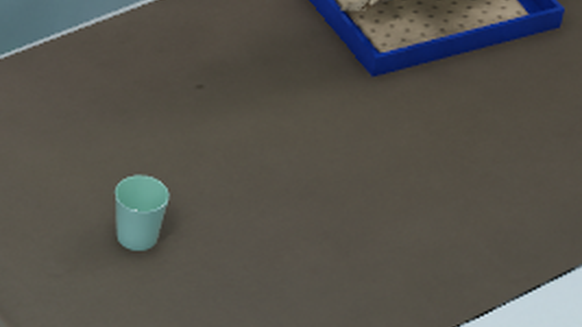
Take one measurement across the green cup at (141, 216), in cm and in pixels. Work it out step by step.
Actual size ~ 10.4 cm
Edges: (141, 177), (141, 250)
Apparent size = 250 - 177 = 73 px
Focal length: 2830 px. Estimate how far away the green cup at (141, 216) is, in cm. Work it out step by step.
Distance from the camera = focal length * actual size / apparent size = 2830 * 10.4 / 73 = 403.2 cm
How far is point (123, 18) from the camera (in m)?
4.450
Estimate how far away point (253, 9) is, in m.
4.504
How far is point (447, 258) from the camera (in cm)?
408.7
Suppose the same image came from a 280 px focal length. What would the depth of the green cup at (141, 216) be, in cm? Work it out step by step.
Distance from the camera = focal length * actual size / apparent size = 280 * 10.4 / 73 = 39.9 cm
